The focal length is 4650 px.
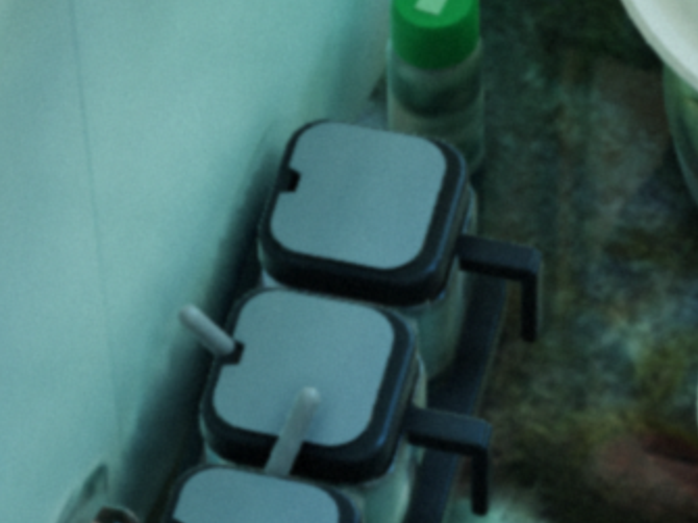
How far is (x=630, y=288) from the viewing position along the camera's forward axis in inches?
77.61

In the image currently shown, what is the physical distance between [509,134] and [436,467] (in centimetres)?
19.2

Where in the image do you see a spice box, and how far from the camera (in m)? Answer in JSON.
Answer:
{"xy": [346, 246], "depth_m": 1.864}

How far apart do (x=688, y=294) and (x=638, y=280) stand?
22 millimetres

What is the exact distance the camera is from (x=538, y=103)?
6.675ft

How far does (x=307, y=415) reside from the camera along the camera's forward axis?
1.79 meters

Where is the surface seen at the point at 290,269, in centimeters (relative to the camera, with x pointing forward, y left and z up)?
(186.6, 2.3, -0.3)

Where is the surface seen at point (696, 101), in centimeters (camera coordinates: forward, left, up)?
(191.8, -14.3, 6.6)

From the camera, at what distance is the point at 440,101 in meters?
1.96

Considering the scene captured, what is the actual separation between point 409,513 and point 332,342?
8.7 cm

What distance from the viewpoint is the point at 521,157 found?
2.02 meters

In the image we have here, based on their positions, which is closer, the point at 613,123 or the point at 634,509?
the point at 634,509

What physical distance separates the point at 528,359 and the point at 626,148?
0.12m

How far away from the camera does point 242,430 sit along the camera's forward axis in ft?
5.94

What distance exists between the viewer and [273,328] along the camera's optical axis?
1.84m

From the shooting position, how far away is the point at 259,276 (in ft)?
6.22

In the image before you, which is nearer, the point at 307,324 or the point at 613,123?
the point at 307,324

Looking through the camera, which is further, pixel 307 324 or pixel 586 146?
pixel 586 146
